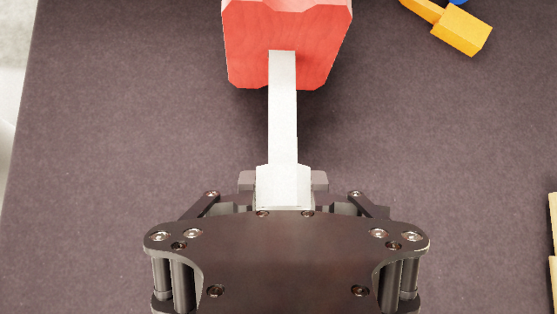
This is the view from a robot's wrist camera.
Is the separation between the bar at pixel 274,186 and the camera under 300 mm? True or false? True
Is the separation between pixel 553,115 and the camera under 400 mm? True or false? True
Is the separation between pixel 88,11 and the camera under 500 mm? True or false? True
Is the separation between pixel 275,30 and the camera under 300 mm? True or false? True
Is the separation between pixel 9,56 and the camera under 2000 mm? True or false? True
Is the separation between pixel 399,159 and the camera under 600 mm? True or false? True
